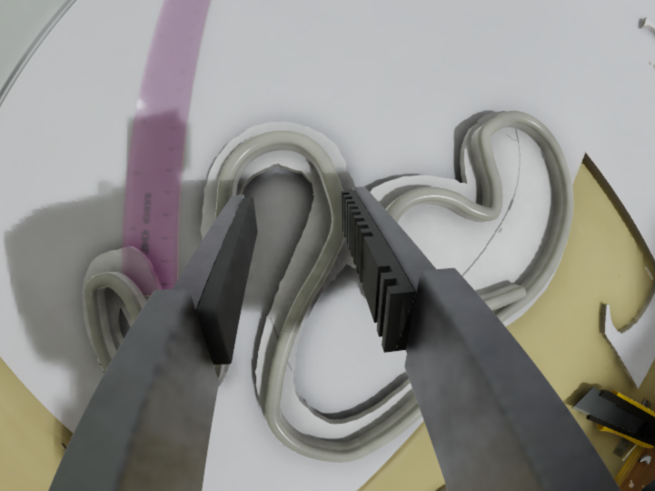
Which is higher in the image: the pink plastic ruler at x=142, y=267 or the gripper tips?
In the image, the gripper tips appear higher than the pink plastic ruler at x=142, y=267.

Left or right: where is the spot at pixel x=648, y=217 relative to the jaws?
Right, as far as I can tell.

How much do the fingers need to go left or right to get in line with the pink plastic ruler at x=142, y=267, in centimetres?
Roughly 7.0 cm to the left.

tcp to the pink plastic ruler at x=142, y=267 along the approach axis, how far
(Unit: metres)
Close to 0.027 m.

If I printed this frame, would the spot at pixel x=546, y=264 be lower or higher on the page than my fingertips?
The spot at pixel x=546, y=264 is lower in the frame.

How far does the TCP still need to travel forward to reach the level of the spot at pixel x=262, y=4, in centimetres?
Approx. 9.5 cm.

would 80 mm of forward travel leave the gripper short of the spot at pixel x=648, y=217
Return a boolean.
false

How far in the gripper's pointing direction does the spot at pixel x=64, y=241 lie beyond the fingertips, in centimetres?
The spot at pixel x=64, y=241: 4.1 cm.

